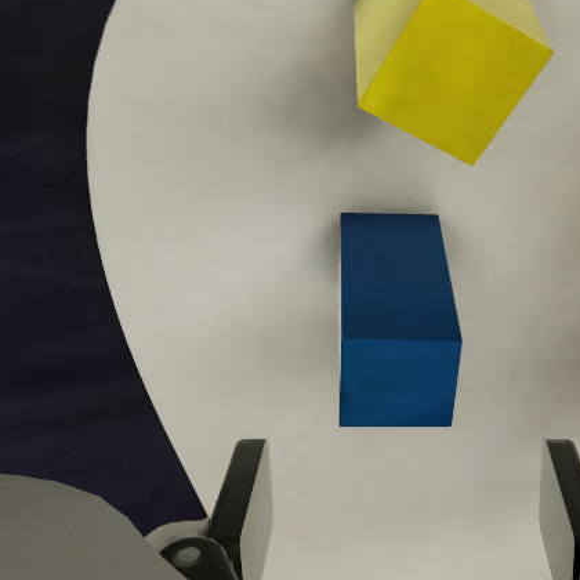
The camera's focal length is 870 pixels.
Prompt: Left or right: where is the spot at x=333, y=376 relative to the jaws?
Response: Left, that's it.

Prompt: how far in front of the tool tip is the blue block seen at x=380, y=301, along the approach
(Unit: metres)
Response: Estimated 0.035 m.

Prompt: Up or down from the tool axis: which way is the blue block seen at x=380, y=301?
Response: You'd move up.

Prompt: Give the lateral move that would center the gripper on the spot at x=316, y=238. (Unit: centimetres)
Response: Approximately 2.6 cm left.

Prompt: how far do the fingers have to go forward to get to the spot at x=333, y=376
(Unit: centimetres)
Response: Still 9.5 cm.

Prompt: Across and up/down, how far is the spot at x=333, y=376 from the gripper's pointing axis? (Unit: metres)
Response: It's 0.023 m left and 0.023 m down.

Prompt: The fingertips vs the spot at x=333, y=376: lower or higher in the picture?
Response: In the picture, the fingertips appear lower than the spot at x=333, y=376.

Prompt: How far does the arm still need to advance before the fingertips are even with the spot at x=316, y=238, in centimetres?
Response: Roughly 7.9 cm.

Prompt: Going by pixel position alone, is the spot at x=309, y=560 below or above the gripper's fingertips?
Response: In the photo, the spot at x=309, y=560 is below the gripper's fingertips.

